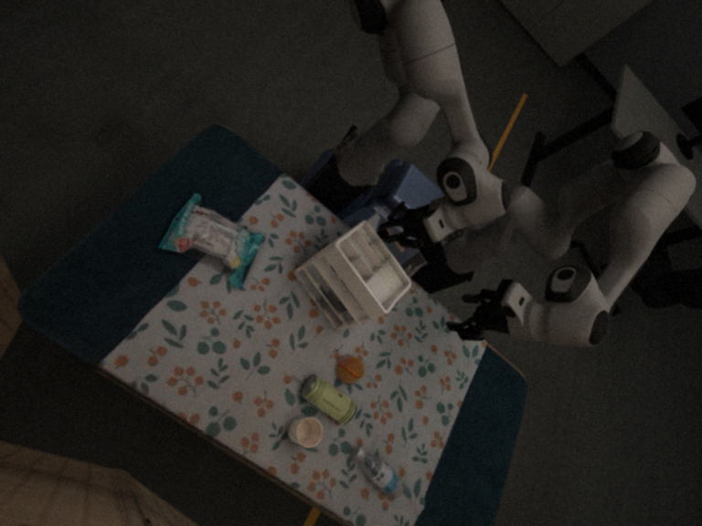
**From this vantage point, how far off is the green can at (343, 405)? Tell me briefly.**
Close to 112.1 cm.

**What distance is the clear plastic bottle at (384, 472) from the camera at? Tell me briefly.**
Depth: 113.9 cm.

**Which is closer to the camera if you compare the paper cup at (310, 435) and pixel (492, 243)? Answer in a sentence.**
The paper cup at (310, 435) sits closer.

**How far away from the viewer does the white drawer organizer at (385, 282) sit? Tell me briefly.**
Maybe 114.7 cm.

